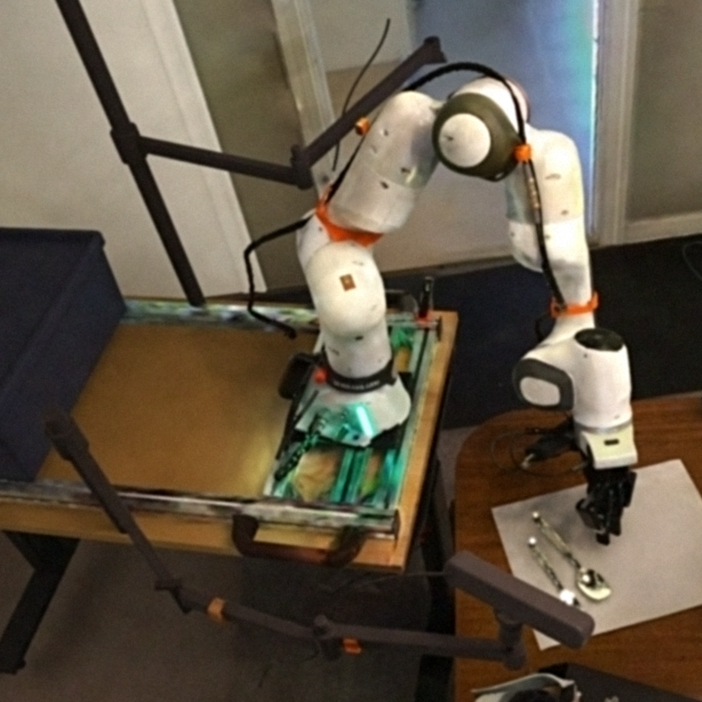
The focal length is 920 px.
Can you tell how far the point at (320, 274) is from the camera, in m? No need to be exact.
1.4

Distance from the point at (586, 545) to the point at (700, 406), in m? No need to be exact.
0.4

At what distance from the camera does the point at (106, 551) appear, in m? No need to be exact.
2.7

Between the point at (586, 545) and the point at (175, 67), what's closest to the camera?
point at (586, 545)

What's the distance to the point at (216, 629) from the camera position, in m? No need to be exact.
2.4

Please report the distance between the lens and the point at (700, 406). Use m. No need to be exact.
1.7

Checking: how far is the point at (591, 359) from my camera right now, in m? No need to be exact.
1.3

